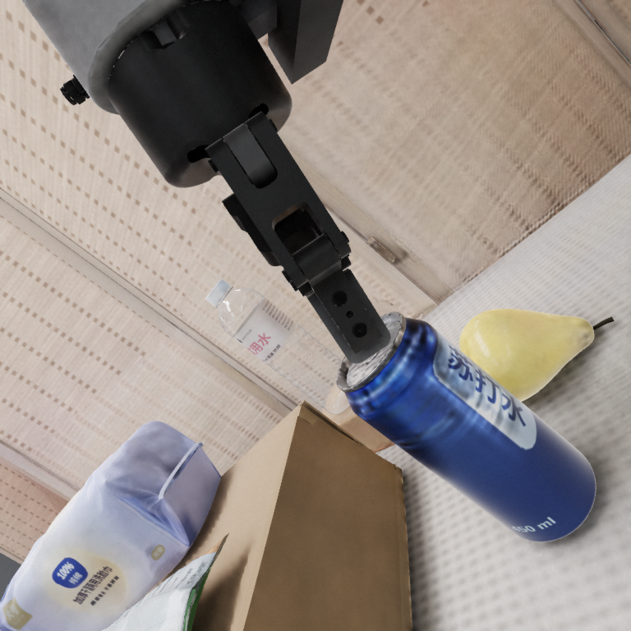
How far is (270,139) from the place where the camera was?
13.8 cm

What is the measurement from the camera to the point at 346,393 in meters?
0.22

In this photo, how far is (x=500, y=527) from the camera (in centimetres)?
26.6

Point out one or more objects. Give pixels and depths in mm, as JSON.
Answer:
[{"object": "clear water bottle", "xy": [290, 338], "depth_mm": 443}, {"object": "yellow pear", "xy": [545, 347], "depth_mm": 289}, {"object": "blue drink can", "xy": [499, 464], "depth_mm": 206}, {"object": "snack packet", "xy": [186, 582], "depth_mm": 235}]

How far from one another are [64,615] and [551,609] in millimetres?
410

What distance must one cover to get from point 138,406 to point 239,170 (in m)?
0.87

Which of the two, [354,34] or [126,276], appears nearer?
[354,34]

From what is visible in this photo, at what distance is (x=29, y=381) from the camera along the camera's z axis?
85.8cm

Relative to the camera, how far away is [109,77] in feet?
0.55

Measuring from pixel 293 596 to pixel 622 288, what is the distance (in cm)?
32.6

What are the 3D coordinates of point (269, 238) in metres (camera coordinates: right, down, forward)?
(-0.016, -0.027, 0.140)

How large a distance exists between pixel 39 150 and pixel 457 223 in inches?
26.23

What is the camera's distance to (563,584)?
21.4 cm

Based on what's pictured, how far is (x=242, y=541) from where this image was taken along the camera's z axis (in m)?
0.28

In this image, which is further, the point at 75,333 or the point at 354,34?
the point at 75,333

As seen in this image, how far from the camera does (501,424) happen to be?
206mm

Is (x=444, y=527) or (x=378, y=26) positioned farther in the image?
(x=378, y=26)

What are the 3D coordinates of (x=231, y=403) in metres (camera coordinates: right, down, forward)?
(-0.191, 0.200, 0.900)
